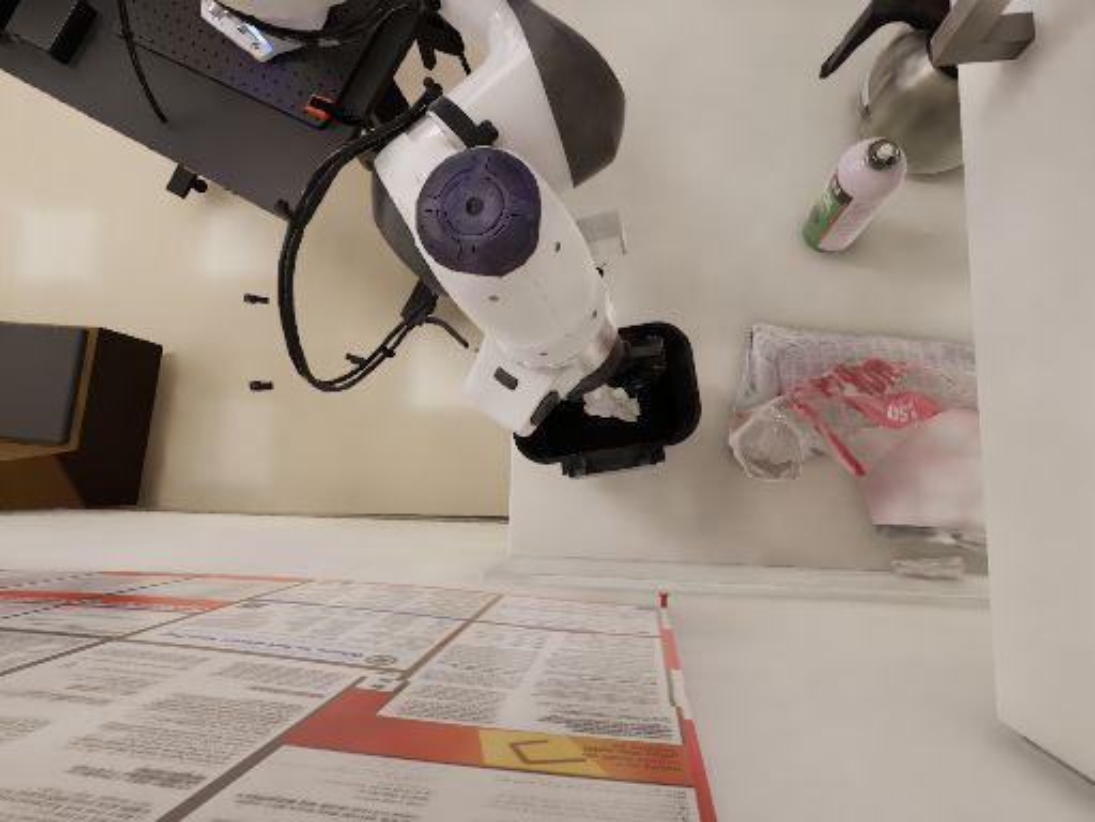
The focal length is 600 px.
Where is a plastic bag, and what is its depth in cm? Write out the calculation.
Position in the image: (856, 437)
Edge pixels: (746, 471), (952, 368)
Apparent size = √((952 − 746)² + (471 − 368)²) = 230 px
Real size ≈ 24.7 cm
Distance = focal length × real size / apparent size = 600 × 24.7 / 230 = 64.4 cm
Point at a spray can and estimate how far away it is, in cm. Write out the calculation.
Position in the image: (873, 178)
Edge pixels: (829, 175), (874, 214)
Apparent size = √((874 − 829)² + (214 − 175)²) = 60 px
Real size ≈ 6.2 cm
Distance = focal length × real size / apparent size = 600 × 6.2 / 60 = 62.0 cm
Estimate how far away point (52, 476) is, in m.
1.501
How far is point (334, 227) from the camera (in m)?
1.832
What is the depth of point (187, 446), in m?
1.816
